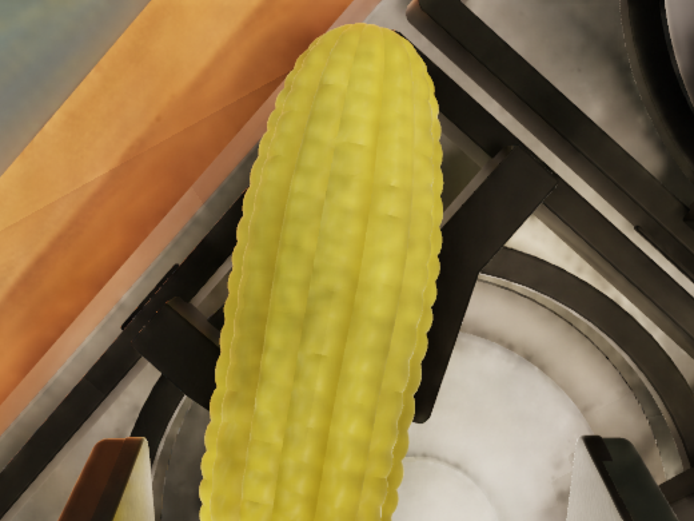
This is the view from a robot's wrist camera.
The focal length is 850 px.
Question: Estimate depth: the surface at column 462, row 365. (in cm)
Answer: 16.4 cm

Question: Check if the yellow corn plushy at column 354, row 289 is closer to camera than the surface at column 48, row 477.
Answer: yes

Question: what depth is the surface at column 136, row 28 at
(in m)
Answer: 0.179 m

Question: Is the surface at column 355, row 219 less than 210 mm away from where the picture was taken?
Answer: yes

